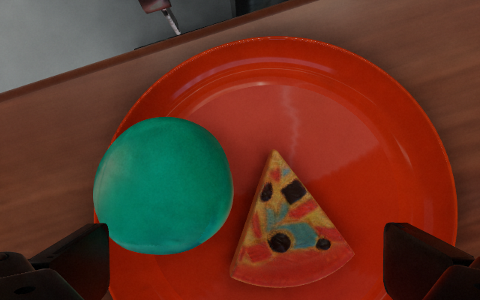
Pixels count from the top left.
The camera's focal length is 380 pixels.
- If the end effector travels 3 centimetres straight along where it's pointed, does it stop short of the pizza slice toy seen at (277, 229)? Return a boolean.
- true
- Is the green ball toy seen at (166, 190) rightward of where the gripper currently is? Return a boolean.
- false
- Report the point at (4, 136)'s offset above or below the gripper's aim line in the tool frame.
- 3.6 centimetres up
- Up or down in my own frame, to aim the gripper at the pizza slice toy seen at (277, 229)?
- down
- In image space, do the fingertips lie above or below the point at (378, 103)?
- below
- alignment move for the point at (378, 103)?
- 7.2 centimetres right, then 5.4 centimetres up
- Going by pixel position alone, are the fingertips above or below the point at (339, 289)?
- above
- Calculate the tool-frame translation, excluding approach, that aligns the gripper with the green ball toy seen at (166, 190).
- 3.1 centimetres left, then 1.5 centimetres up
